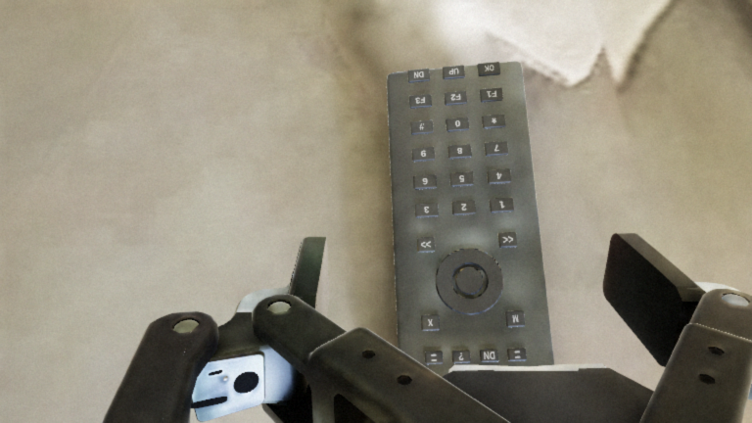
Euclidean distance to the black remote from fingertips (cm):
2.6
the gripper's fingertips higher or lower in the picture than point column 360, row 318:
higher
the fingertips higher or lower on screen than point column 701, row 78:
lower
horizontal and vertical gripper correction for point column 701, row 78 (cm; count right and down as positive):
(+13.9, -3.7)
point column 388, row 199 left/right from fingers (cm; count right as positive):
-2.1
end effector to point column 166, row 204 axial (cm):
6.0
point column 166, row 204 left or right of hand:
left
